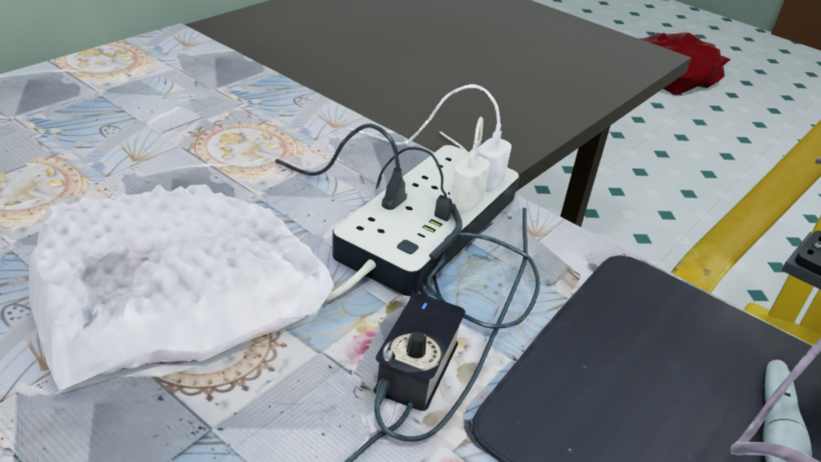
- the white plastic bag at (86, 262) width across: 0.224 m.
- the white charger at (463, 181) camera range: 0.756 m.
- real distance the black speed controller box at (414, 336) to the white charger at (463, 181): 0.214 m.
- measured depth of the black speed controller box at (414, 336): 0.595 m.
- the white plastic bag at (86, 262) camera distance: 0.608 m.
